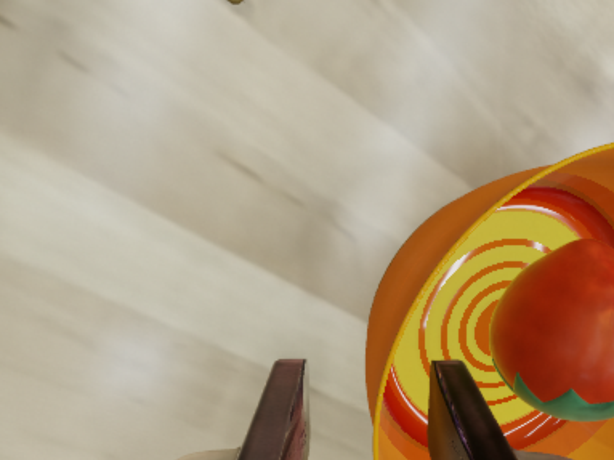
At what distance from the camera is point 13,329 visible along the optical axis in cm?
11.5

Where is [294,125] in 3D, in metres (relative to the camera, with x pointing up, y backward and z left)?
(0.027, -0.117, 0.002)

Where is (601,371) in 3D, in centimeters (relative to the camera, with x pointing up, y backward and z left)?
(-3.3, -9.0, -7.0)

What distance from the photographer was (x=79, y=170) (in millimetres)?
112

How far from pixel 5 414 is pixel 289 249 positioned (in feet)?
0.285

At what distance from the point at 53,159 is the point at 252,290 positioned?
0.057 meters

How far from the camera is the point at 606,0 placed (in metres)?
0.123

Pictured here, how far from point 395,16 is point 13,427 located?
0.150 m

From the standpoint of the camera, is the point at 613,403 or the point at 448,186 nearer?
the point at 613,403

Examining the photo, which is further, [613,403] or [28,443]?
[28,443]

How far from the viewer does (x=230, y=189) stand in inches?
4.61

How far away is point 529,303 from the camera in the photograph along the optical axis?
10.4 cm

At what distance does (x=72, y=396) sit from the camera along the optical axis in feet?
0.395

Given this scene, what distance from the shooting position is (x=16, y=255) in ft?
0.370

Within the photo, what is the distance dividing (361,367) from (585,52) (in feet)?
0.391

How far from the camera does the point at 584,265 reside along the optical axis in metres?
0.103

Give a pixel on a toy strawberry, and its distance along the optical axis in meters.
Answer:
(574, 358), 0.092 meters
